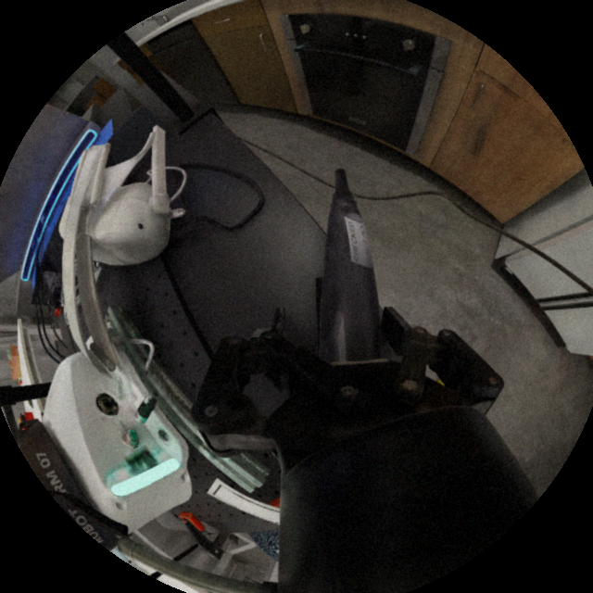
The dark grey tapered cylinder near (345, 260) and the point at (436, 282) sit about 35.8 in from each other.
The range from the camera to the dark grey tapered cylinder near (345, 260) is 5.9 in.
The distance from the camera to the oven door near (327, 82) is 22.9 in.
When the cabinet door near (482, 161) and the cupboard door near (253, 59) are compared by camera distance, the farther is the cupboard door.
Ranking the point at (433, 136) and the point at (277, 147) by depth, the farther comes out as the point at (277, 147).
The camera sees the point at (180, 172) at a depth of 9.5 in.
